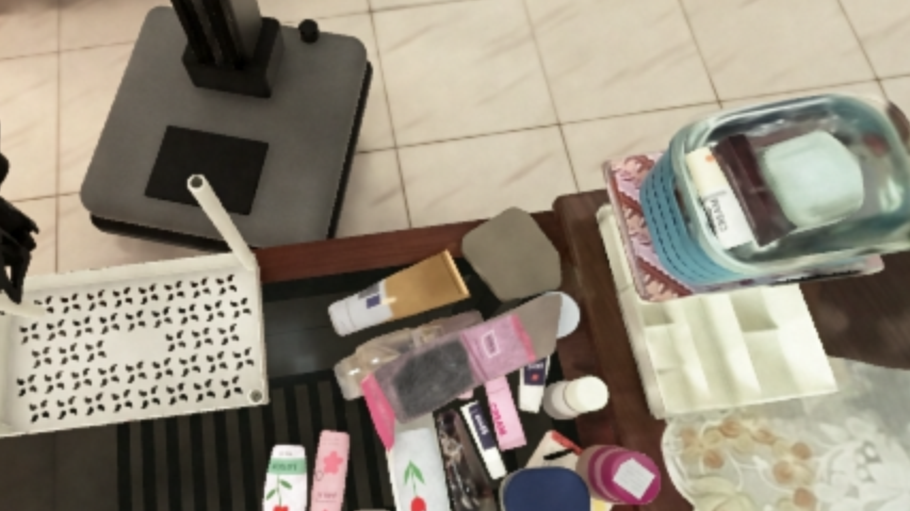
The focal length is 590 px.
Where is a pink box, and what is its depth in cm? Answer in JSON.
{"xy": [631, 165], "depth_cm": 63.9}
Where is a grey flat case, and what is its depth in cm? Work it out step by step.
Position in the image: (527, 267)
Opposite edges: (485, 280), (545, 235)
Apparent span = sqrt((545 - 485)**2 + (280 - 235)**2) = 75 px
Physical span ~ 10.3 cm
Distance = focal length * physical span / apparent span = 590 * 10.3 / 75 = 81.0 cm
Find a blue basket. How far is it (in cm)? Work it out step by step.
Position in the image: (813, 171)
Opposite edges: (778, 100), (805, 270)
Apparent span = sqrt((805 - 778)**2 + (270 - 100)**2) = 172 px
Physical span ~ 16.1 cm
Distance = focal length * physical span / apparent span = 590 * 16.1 / 172 = 55.2 cm
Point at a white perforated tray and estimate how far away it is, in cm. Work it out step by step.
Position in the image: (1, 360)
Opposite edges: (109, 266), (127, 421)
Apparent span = sqrt((127 - 109)**2 + (421 - 266)**2) = 156 px
Physical span ~ 19.1 cm
Distance = focal length * physical span / apparent span = 590 * 19.1 / 156 = 72.2 cm
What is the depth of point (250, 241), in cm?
109.6
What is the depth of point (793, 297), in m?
0.65
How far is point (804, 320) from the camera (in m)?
0.64
